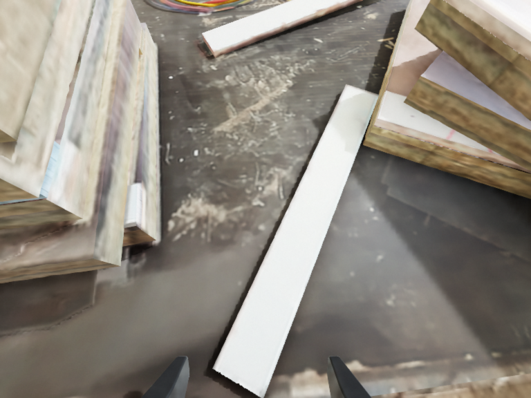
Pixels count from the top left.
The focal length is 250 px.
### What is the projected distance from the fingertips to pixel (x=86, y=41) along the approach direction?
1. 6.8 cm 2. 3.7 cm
1.

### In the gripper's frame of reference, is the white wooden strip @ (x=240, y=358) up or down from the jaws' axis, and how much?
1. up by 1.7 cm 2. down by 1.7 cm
2.

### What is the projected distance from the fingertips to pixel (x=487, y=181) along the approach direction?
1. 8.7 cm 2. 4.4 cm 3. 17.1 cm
1.

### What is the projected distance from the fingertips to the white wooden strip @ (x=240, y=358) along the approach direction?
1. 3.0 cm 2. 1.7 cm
2.

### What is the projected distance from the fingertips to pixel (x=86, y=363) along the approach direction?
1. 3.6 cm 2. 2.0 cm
2.

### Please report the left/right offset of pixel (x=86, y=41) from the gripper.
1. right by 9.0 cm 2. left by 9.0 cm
2.

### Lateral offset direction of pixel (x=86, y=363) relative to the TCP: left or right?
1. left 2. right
1.

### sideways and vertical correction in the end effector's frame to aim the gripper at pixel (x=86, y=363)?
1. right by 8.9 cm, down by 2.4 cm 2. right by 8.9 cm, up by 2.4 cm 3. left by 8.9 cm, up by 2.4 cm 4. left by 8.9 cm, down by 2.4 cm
4.

